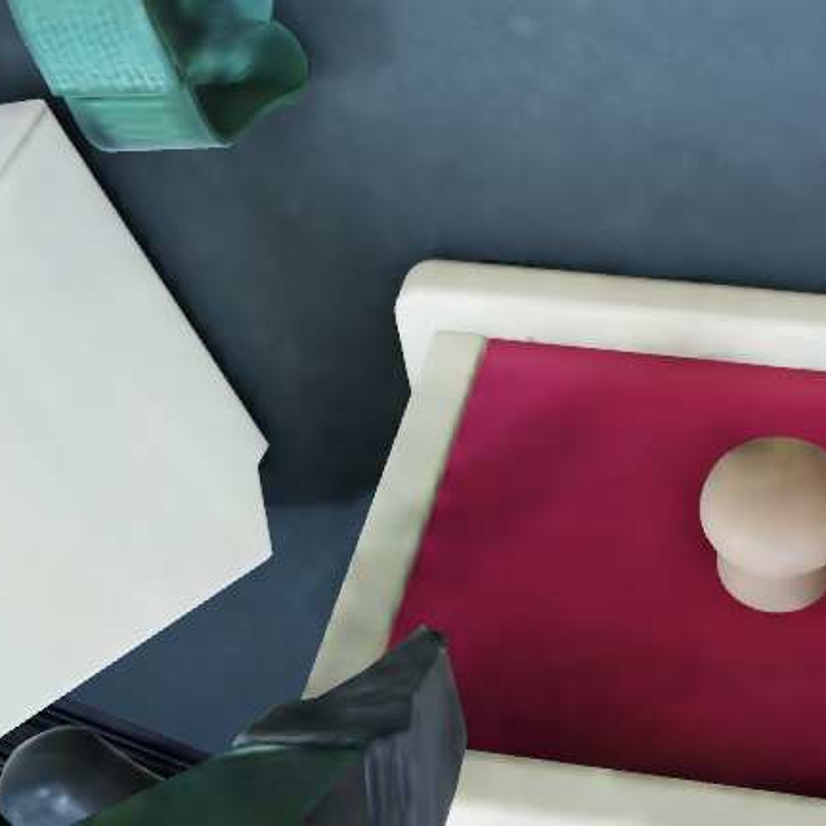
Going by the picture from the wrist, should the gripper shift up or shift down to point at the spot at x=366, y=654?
Down
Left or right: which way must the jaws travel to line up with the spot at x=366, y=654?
Left
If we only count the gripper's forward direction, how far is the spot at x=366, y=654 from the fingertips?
~8.1 cm
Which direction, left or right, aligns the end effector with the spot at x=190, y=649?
Left
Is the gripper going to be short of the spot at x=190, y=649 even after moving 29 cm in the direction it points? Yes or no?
No
